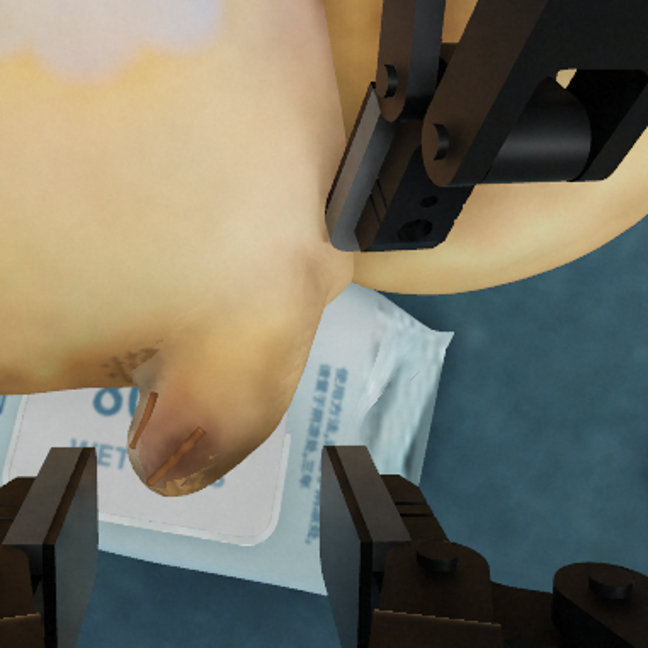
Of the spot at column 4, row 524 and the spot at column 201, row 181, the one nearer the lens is the spot at column 4, row 524.
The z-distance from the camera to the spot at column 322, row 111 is 17 centimeters.
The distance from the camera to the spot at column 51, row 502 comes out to 13 centimeters.
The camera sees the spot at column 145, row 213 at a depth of 15 centimeters.
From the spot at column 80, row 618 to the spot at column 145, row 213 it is 6 centimeters.
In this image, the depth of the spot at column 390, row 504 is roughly 13 centimeters.
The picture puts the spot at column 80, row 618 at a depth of 14 centimeters.
